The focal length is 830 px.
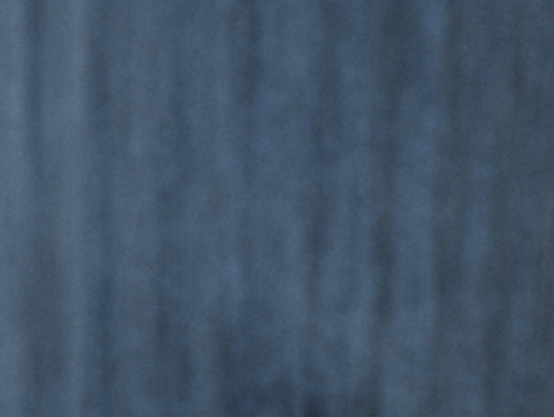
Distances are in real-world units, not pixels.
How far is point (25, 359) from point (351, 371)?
0.062 feet

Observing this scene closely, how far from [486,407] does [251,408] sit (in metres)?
0.015

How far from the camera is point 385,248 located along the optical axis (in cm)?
4.7

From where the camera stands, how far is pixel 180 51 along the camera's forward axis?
0.139 feet

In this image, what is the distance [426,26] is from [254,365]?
21 millimetres

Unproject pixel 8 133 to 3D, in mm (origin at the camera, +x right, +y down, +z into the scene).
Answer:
(-15, -4, 44)

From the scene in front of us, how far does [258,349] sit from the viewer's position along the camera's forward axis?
4.6 cm

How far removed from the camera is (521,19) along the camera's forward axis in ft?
0.154

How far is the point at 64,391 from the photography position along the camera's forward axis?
0.047 meters

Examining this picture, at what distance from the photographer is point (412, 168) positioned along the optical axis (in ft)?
0.151

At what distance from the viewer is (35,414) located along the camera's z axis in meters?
0.048

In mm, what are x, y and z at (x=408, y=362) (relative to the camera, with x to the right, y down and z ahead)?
(8, 9, 49)

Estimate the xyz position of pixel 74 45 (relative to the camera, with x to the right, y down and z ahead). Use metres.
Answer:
(-0.011, -0.009, 0.042)

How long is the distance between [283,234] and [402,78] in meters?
0.010

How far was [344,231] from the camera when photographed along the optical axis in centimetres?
4.6

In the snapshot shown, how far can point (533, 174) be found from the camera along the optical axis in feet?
0.163
